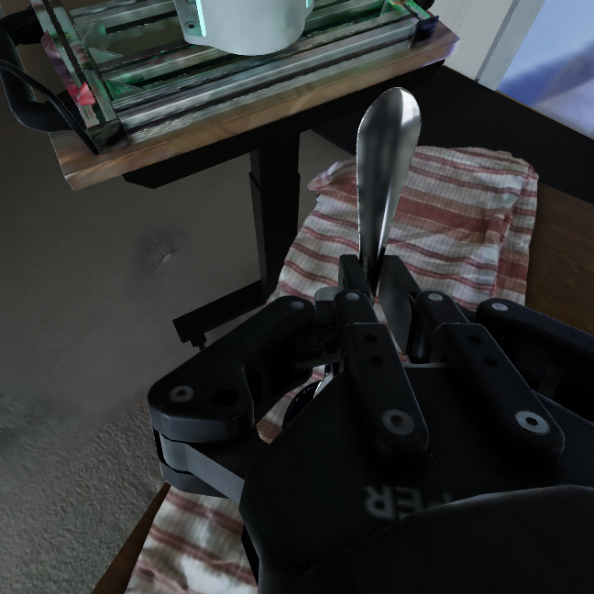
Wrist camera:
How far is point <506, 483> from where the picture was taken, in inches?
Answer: 2.8 inches
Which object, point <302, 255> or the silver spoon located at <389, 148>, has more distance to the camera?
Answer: point <302, 255>
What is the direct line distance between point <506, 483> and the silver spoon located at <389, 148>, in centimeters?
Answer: 10.8 centimeters
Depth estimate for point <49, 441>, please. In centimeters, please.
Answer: 112.6 centimeters
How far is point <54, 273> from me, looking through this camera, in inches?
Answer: 52.8 inches
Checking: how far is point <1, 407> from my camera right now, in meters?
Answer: 1.158 meters
